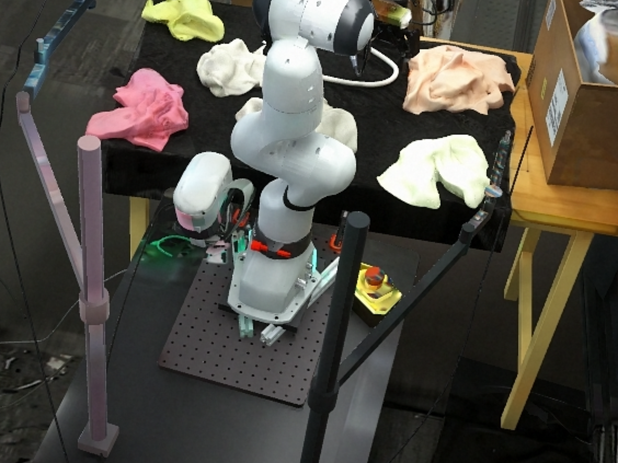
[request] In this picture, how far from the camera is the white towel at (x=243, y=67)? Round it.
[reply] 2.9 metres, roughly.
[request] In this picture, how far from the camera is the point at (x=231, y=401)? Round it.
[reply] 2.4 metres, roughly.
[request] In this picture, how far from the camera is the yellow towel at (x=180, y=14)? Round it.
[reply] 3.0 metres, roughly.
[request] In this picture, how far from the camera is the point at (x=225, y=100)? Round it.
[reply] 2.9 metres, roughly.
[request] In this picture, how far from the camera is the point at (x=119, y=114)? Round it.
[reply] 2.8 metres, roughly.
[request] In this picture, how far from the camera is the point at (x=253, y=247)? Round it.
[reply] 2.4 metres, roughly.
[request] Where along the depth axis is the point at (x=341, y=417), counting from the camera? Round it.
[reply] I'd estimate 2.4 metres.
